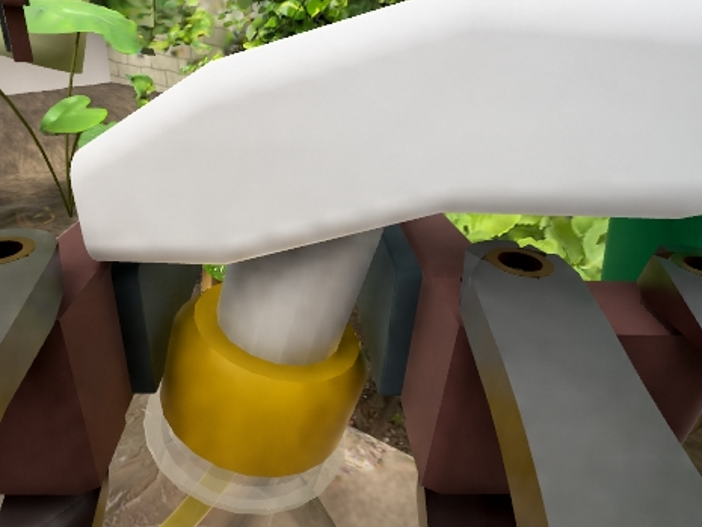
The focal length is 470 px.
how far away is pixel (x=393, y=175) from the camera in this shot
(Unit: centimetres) 4 centimetres
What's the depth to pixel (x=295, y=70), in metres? 0.04 metres
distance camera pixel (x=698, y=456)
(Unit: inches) 25 inches
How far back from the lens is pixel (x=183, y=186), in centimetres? 4 centimetres
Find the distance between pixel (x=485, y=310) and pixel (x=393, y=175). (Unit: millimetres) 14 millimetres
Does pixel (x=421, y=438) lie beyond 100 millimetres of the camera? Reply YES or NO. NO
